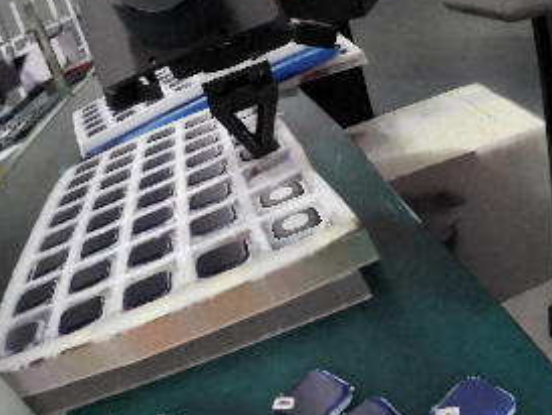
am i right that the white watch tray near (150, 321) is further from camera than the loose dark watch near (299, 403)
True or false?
True

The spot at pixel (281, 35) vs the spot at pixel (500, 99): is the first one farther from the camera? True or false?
False

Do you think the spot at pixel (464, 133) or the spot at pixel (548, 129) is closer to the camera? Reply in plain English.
The spot at pixel (548, 129) is in front.

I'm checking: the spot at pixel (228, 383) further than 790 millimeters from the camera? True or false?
False

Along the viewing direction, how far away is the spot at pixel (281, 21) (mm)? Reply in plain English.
Roughly 284 millimeters.

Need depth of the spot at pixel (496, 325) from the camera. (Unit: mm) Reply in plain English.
308 millimeters.

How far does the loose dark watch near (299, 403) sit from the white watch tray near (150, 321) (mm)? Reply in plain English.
It comes to 122 millimeters.

